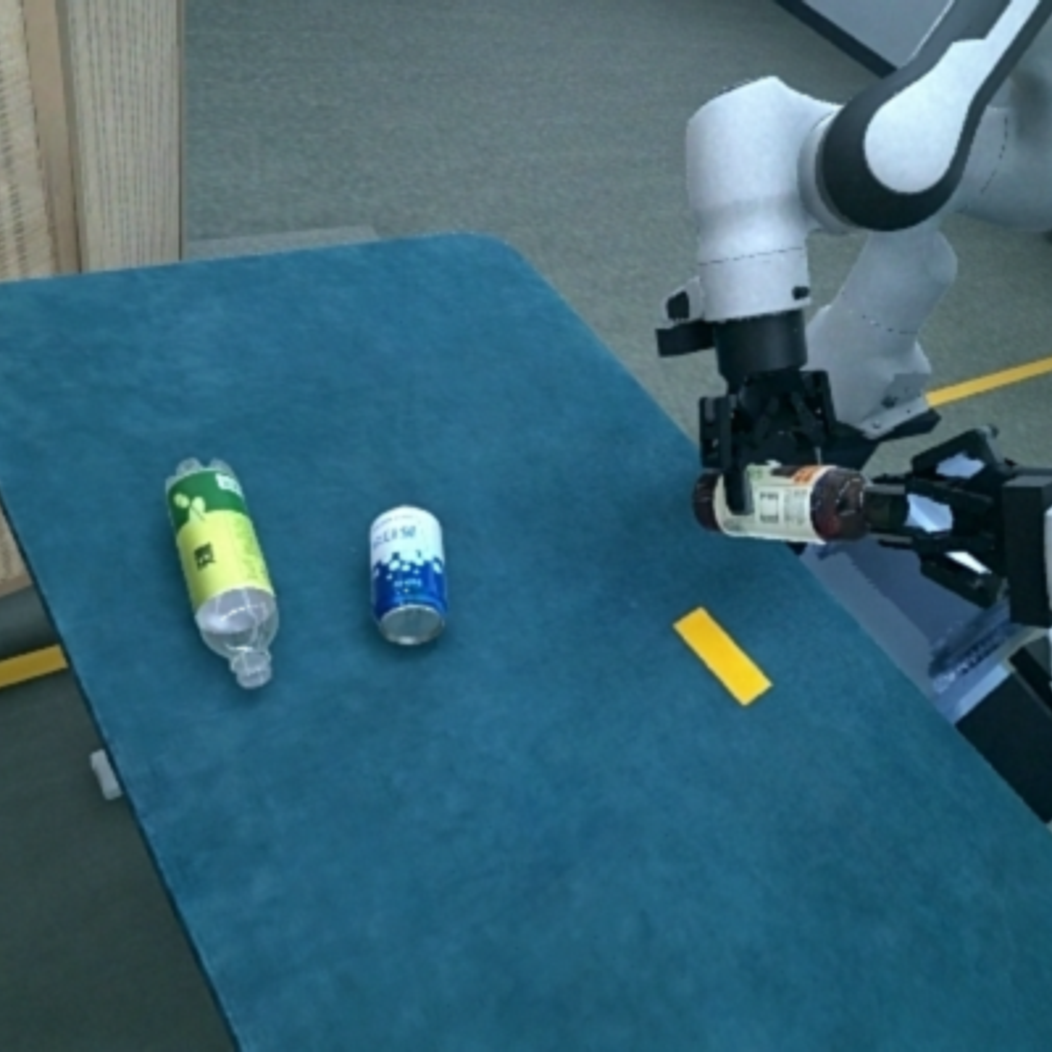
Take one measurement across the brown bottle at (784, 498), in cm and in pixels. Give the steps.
True size ≈ 6.1 cm
Opposite edges: (781, 538), (787, 465)
Apparent size = sqrt((787 - 781)^2 + (538 - 465)^2) = 73 px
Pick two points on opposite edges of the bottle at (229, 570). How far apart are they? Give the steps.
True size ≈ 6.0 cm
Opposite edges: (187, 581), (262, 562)
Apparent size = sqrt((262 - 187)^2 + (581 - 562)^2) = 77 px
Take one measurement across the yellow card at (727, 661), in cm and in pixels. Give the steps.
True size ≈ 10.3 cm
Opposite edges: (686, 615), (757, 694)
Apparent size = sqrt((757 - 686)^2 + (694 - 615)^2) = 106 px
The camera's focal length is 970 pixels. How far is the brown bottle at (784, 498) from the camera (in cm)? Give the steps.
Distance from the camera = focal length * true size / apparent size = 970 * 6.1 / 73 = 81.1 cm
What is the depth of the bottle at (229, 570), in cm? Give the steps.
Distance from the camera = focal length * true size / apparent size = 970 * 6.0 / 77 = 75.6 cm
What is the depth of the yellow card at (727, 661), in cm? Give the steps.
Distance from the camera = focal length * true size / apparent size = 970 * 10.3 / 106 = 94.3 cm
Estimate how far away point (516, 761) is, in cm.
80.8
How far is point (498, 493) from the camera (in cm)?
101.4
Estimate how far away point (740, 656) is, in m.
0.956
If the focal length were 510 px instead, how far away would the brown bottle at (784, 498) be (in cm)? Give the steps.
Distance from the camera = focal length * true size / apparent size = 510 * 6.1 / 73 = 42.6 cm
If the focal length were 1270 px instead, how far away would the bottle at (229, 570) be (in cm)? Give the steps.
Distance from the camera = focal length * true size / apparent size = 1270 * 6.0 / 77 = 99.0 cm
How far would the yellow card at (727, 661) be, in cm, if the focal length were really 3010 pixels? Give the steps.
Distance from the camera = focal length * true size / apparent size = 3010 * 10.3 / 106 = 292.5 cm
